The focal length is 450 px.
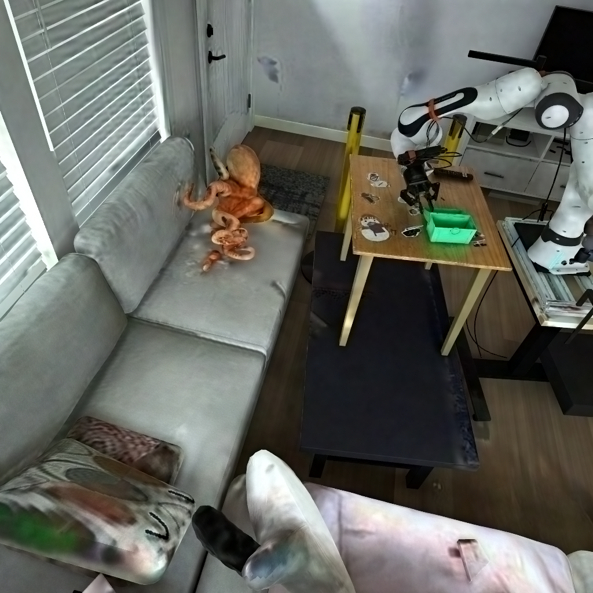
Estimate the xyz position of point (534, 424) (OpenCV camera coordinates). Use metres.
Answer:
(1.132, 0.606, 2.148)

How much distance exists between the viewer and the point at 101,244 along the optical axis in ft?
5.15

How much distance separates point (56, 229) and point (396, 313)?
135.8 centimetres

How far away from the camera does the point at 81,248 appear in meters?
1.57

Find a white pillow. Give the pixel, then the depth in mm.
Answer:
(294, 547), 1036 mm

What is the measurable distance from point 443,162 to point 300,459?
5.074 ft

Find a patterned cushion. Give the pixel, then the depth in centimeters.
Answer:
(113, 515), 109.2 centimeters

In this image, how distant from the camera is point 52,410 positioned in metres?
1.39

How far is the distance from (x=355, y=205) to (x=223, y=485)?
1020 millimetres

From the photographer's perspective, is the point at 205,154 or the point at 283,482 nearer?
the point at 283,482

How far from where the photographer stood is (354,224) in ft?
4.92

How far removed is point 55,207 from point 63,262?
0.22 metres

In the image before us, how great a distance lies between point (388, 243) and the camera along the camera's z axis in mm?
1447

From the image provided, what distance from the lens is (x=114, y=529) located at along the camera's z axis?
106.6 cm

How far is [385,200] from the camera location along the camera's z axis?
1614mm

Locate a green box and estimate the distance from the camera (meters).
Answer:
[456, 223], 1.502 meters

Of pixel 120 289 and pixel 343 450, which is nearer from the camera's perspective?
pixel 343 450

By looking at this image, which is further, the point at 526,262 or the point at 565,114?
the point at 526,262

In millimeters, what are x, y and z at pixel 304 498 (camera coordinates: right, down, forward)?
(21, 551, 1232)

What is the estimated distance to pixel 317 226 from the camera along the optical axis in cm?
303.8
